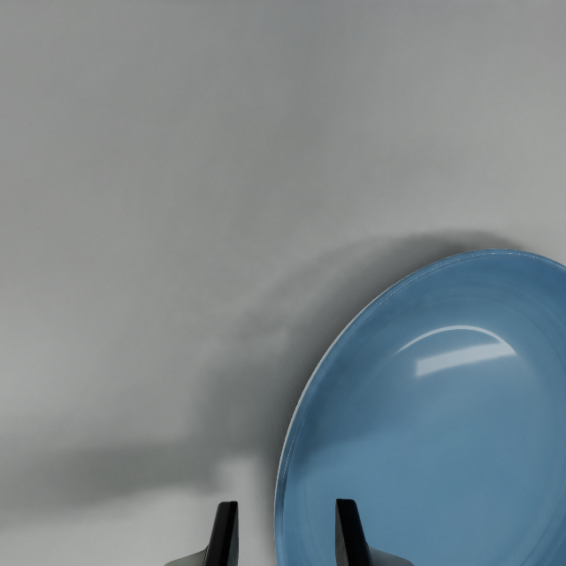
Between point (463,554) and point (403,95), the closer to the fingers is point (463,554).
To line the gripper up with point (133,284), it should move 5.6 cm to the left and 8.1 cm up.
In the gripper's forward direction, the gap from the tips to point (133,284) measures 1.9 cm.
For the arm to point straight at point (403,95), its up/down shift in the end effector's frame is 15.9 cm up.
